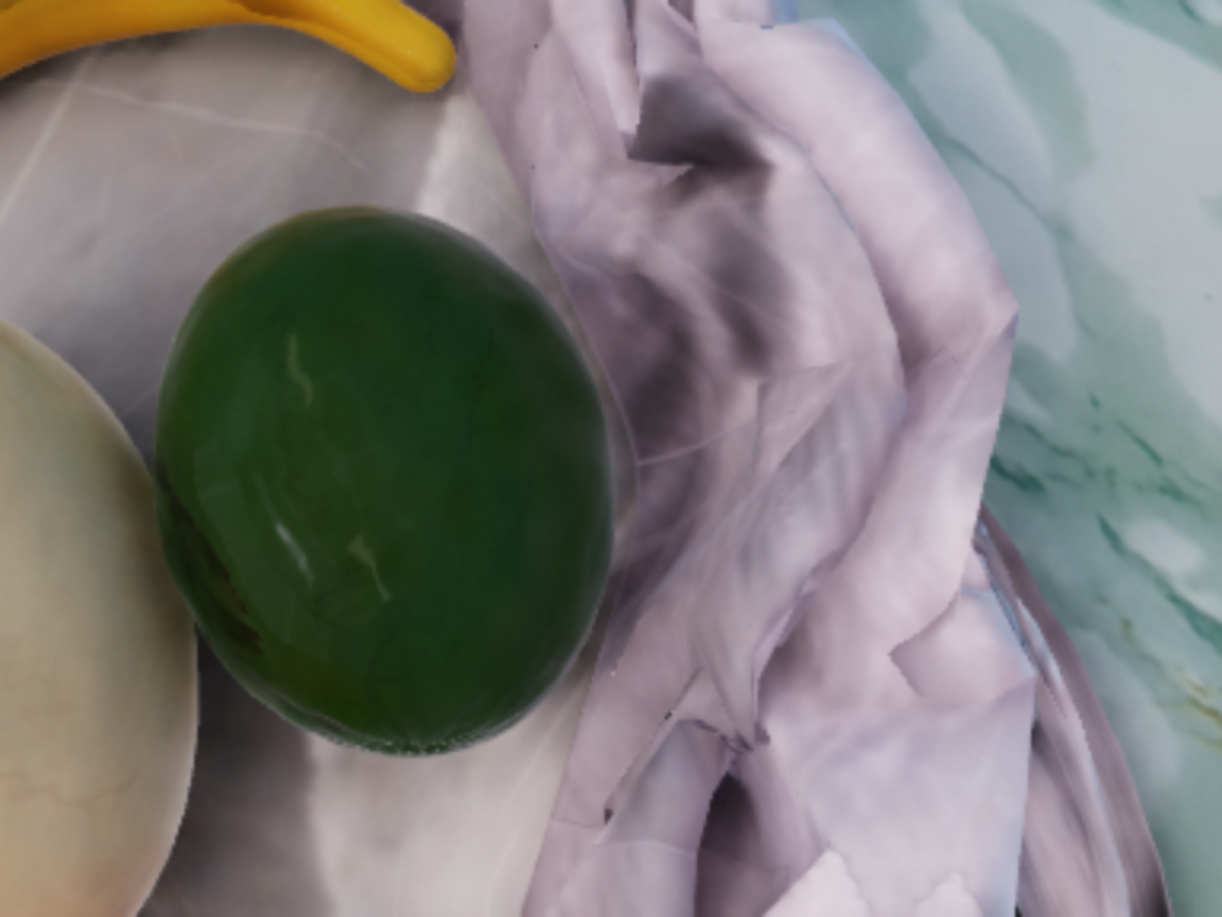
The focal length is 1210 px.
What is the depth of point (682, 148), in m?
0.173
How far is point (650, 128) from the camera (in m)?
0.174
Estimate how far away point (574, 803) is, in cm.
17.0
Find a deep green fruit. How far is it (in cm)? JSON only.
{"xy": [377, 428], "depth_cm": 13.0}
